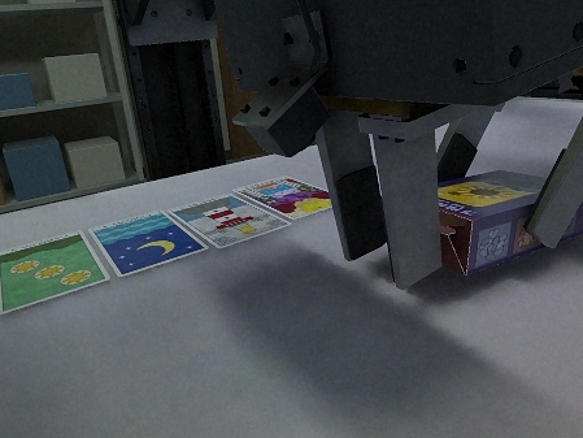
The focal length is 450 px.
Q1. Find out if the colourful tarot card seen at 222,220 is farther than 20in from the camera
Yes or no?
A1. no

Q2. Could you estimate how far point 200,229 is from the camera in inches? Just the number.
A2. 12.8

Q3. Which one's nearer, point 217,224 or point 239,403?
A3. point 239,403

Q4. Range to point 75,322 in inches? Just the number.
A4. 9.0

